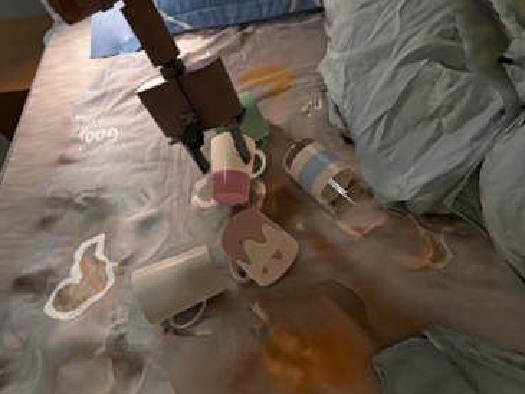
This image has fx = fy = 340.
Question: Before I go further, how long is the clear container near (x=308, y=161) (centimetres)? Answer in JSON.
Answer: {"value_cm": 14.8}

Question: Am I right that the clear container near (x=308, y=161) is wider than 10 centimetres? Answer in JSON.
Answer: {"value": false}

Question: need width of the pink mug near (x=249, y=235)
Answer in centimetres. Answer in JSON.
Answer: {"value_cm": 11.6}

Question: How far off is the pink mug near (x=249, y=235) from the clear container near (x=308, y=161) (centimetres)? Answer in JSON.
Answer: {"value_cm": 16.2}

Question: closest to cam between the off-white mug near (x=169, y=298) and the clear container near (x=308, y=161)? Answer in JSON.
Answer: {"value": "off-white mug"}

